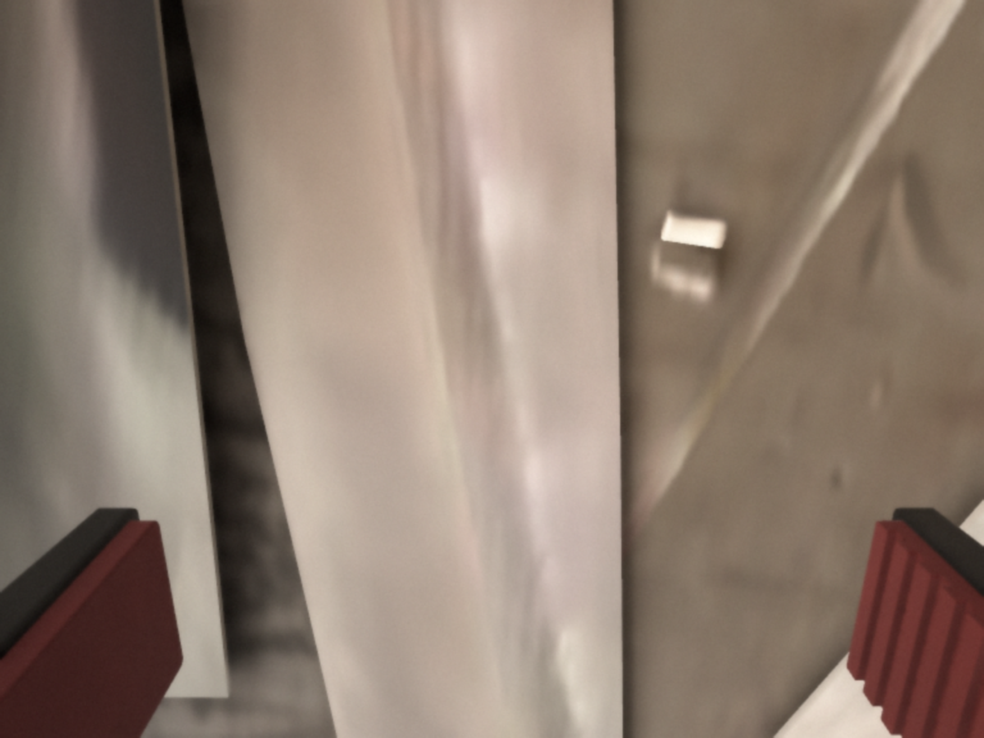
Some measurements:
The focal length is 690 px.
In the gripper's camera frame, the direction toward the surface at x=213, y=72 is up.
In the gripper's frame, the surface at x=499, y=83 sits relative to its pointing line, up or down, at 6.1 centimeters up.
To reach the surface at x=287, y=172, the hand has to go left.
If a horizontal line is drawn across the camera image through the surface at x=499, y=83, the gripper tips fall below it.
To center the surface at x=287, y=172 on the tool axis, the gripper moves 3.8 centimeters to the left and 4.7 centimeters up.
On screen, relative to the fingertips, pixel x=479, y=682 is lower.
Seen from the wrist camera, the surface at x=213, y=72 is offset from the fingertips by 4.8 centimeters to the left.
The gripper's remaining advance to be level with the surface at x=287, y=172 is 3.9 centimeters.
